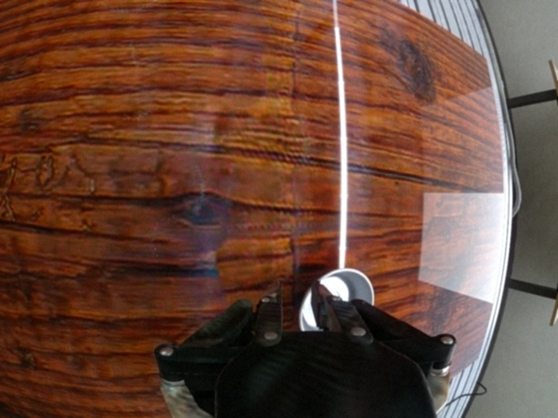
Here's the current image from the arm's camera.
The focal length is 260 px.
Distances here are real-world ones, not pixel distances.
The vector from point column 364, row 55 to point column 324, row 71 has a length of 2.4 inches.
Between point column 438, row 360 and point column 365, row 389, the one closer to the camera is point column 365, row 389.
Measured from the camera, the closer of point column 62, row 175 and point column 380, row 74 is point column 62, row 175.
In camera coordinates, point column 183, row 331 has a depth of 7.5 inches.
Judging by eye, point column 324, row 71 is 8.7 inches from the camera.
